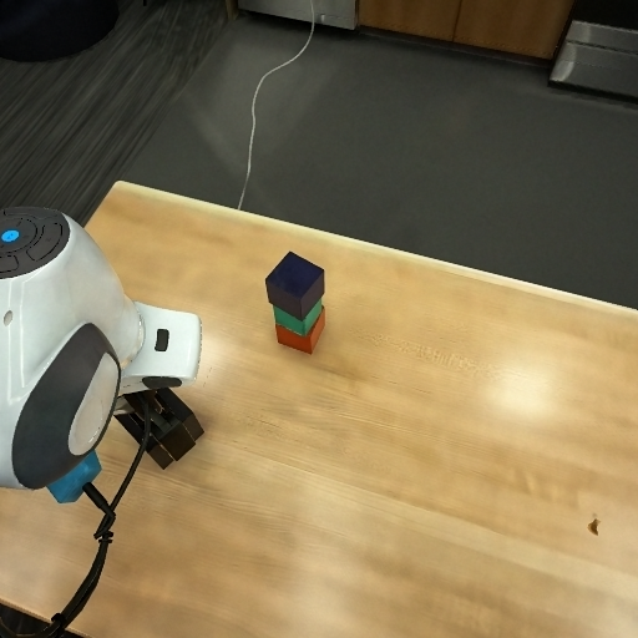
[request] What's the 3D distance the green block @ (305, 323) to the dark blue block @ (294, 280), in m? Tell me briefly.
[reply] I'd say 0.07 metres.
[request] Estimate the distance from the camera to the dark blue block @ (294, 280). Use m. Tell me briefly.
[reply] 0.63 metres or so.
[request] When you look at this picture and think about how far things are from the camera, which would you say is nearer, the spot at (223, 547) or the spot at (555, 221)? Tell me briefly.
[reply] Going with the spot at (223, 547).
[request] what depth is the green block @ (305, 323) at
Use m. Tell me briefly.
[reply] About 0.67 metres.
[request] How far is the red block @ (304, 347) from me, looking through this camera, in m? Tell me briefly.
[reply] It's about 0.73 metres away.
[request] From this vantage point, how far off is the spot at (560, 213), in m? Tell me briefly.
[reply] It's roughly 2.18 metres from the lens.
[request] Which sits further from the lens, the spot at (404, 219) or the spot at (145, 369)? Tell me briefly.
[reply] That would be the spot at (404, 219).
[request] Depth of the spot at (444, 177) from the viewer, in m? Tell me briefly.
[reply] Its depth is about 2.28 metres.
